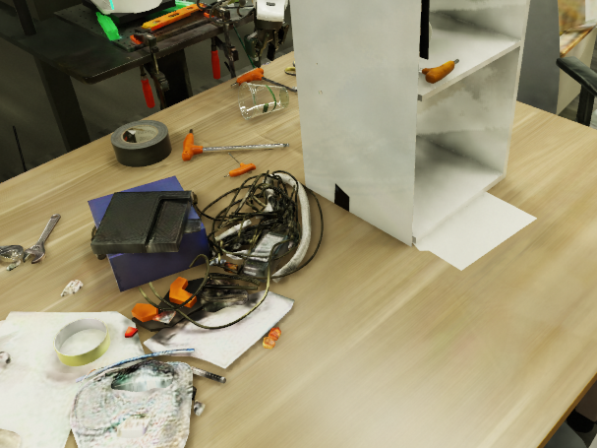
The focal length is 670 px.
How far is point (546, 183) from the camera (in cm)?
141.9
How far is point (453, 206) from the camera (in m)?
1.340
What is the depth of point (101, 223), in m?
1.185
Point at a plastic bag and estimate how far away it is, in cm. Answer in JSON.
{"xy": [118, 416], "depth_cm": 97.4}
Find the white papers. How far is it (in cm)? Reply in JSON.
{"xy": [42, 419], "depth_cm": 98.5}
